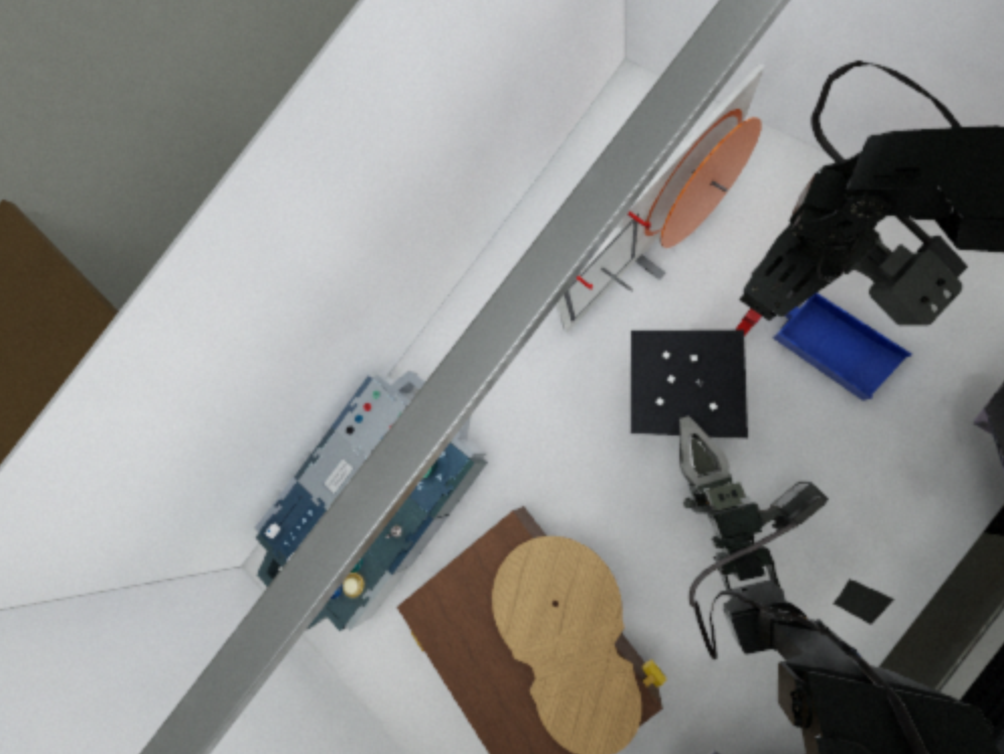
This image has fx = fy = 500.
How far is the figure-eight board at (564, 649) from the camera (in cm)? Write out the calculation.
Actual size ≈ 13.2 cm
Edge pixels: (524, 663), (622, 630)
Size in the image = √((622 - 524)² + (663 - 630)²) = 103 px
Depth = focal length × actual size / size in the image = 500 × 13.2 / 103 = 64.1 cm
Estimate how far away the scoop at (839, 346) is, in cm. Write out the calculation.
Actual size ≈ 8.6 cm
Edge pixels: (822, 372), (858, 320)
Size in the image = √((858 - 822)² + (372 - 320)²) = 63 px
Depth = focal length × actual size / size in the image = 500 × 8.6 / 63 = 68.3 cm
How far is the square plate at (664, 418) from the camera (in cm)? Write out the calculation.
Actual size ≈ 11.4 cm
Edge pixels: (689, 330), (689, 417)
Size in the image = 417 - 330 = 87 px
Depth = focal length × actual size / size in the image = 500 × 11.4 / 87 = 65.5 cm
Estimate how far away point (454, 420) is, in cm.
28.9
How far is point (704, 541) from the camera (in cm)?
70.1
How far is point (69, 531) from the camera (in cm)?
54.0
